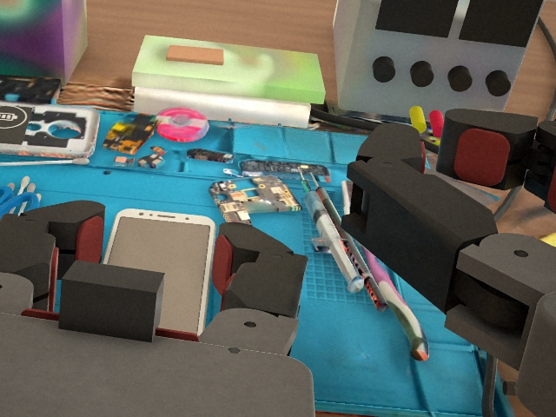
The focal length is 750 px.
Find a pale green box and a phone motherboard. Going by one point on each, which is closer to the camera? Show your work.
Pale green box: pixel (288, 75), depth ≈ 69.5 cm
Phone motherboard: pixel (268, 195), depth ≈ 59.4 cm
Comparison: 59.4 < 69.5
Answer: phone motherboard
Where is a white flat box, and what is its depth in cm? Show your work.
Position in the image: (298, 115)
Edges: (134, 99), (309, 115)
Span in pixels = sqrt((309 - 134)^2 + (115 - 99)^2) = 176 px
Real span ≈ 16.0 cm
Distance from the camera = focal length * real span / span in pixels = 750 * 16.0 / 176 = 68.2 cm
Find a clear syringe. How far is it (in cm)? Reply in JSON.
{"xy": [321, 214], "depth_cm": 56.4}
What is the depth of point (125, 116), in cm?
66.9
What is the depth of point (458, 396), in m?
0.456
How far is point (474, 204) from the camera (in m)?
0.360
